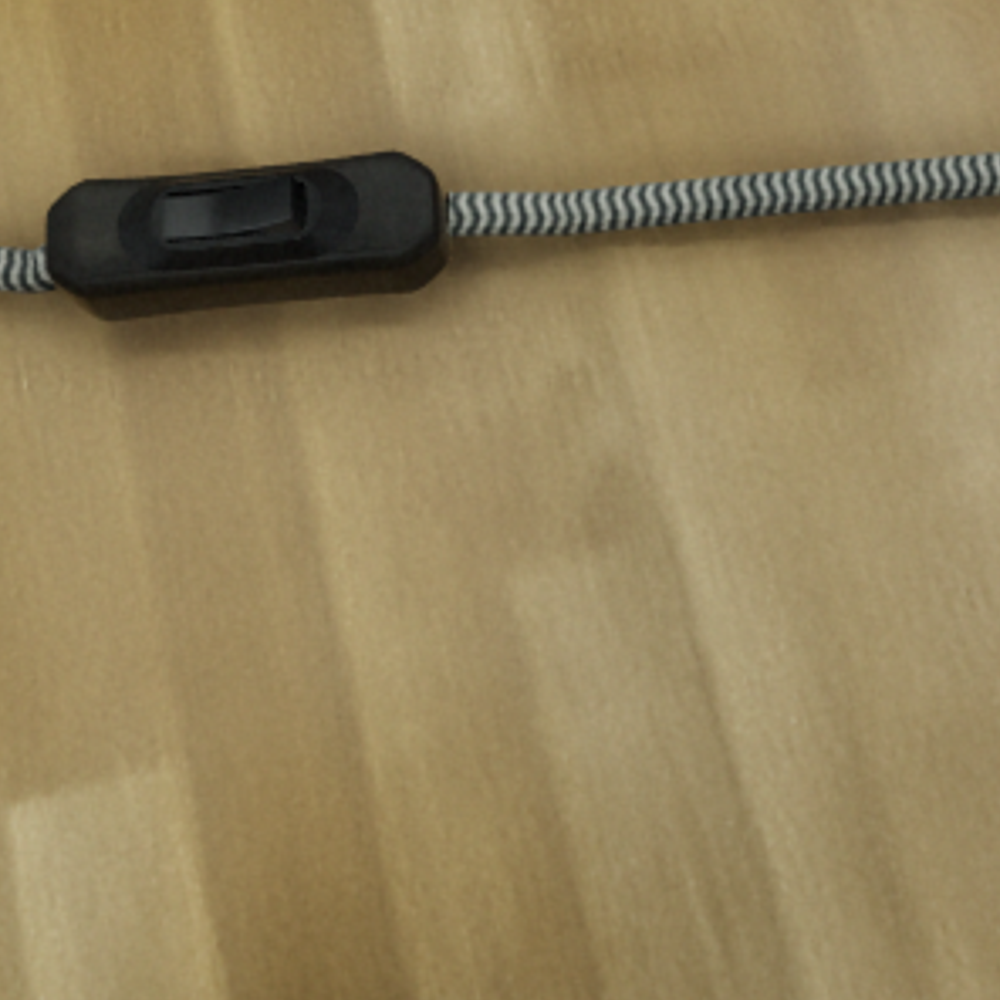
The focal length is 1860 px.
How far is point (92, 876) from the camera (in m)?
0.273
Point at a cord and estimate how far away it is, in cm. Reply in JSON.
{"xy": [592, 211], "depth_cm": 30.0}
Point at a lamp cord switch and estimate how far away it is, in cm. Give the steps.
Pixel: (295, 244)
Endpoints: (239, 169), (253, 303)
Apparent size = √((253 - 239)² + (303 - 169)²) = 135 px
Actual size ≈ 2.1 cm
Depth = focal length · actual size / apparent size = 1860 · 2.1 / 135 = 28.9 cm
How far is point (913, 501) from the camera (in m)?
0.293
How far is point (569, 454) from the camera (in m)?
0.295
